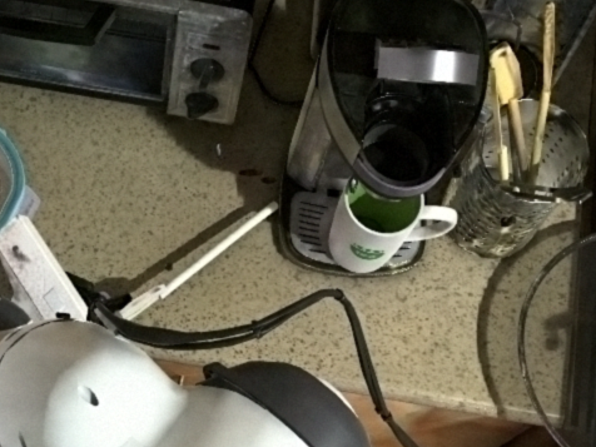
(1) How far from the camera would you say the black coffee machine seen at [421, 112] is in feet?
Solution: Close to 4.0 feet.
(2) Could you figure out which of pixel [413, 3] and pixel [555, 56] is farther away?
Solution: I think pixel [555, 56].
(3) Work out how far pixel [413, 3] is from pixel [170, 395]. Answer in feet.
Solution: Roughly 1.9 feet.
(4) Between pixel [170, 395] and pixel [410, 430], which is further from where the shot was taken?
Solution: The more distant is pixel [410, 430].
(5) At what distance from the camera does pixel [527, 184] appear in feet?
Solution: The depth is 4.5 feet.
